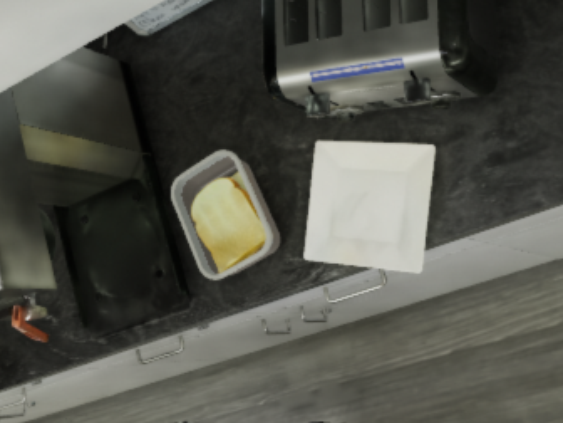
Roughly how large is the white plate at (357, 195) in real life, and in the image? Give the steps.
True size ~ 18.1 cm
Edge pixels: (362, 266), (375, 142)
Size in pixels = sqrt((375 - 362)**2 + (266 - 142)**2) = 125 px
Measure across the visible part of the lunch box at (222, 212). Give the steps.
True size ~ 18.6 cm
Edge pixels: (199, 161), (246, 266)
Size in pixels = sqrt((246 - 199)**2 + (266 - 161)**2) = 115 px
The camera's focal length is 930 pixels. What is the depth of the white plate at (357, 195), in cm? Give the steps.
Distance = focal length * true size / size in pixels = 930 * 18.1 / 125 = 134.7 cm
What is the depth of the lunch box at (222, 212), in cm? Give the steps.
Distance = focal length * true size / size in pixels = 930 * 18.6 / 115 = 150.4 cm
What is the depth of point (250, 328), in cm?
182.3
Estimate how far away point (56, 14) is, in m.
1.019
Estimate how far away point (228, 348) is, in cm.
208.6
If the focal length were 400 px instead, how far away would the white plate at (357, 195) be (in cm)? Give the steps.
Distance = focal length * true size / size in pixels = 400 * 18.1 / 125 = 57.9 cm
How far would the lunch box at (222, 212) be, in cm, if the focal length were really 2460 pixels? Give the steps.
Distance = focal length * true size / size in pixels = 2460 * 18.6 / 115 = 397.9 cm
